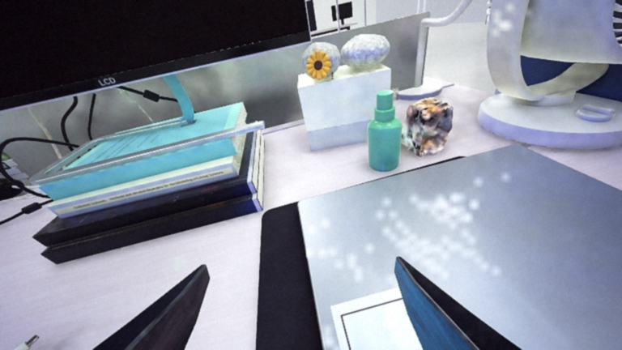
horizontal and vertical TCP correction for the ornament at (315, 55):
0.015 m right; 0.124 m up
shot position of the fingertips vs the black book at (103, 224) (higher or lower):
lower
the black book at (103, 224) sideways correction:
0.269 m left
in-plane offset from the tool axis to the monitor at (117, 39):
0.222 m left; 0.134 m up
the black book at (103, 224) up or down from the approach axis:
down
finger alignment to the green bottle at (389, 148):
0.117 m right; 0.002 m up
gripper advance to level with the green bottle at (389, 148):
0.212 m
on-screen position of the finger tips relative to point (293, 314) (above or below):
above
